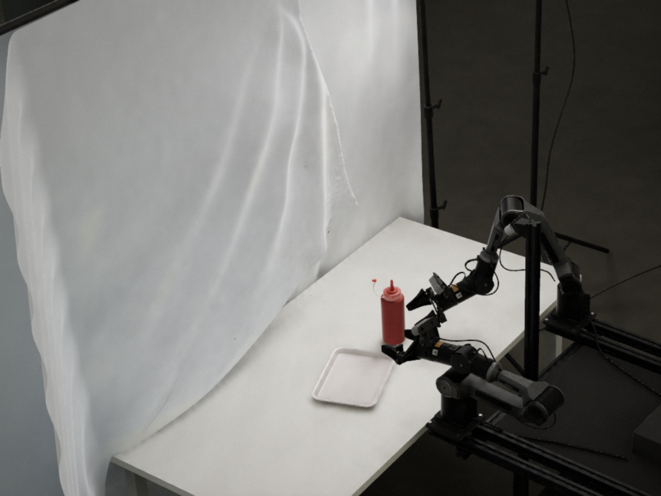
Camera distance of the red sauce bottle at (396, 330)?
[A] 7.70 m [B] 13.10 m [C] 2.66 m [D] 4.53 m
D
For this photo, is the surface at (62, 299) or the surface at (370, 84) closer to the camera?
[A] the surface at (370, 84) [B] the surface at (62, 299)
B
What's the range from the camera to the white tray at (348, 374)?
[A] 9.27 m [B] 4.44 m
B
depth of the surface at (119, 383)
[A] 2.60 m [B] 4.14 m [C] 6.60 m
B
In three-dimensional space, how far apart are the surface at (217, 418) and the surface at (119, 383)?
[A] 0.06 m [B] 0.32 m [C] 0.10 m [D] 0.18 m
B
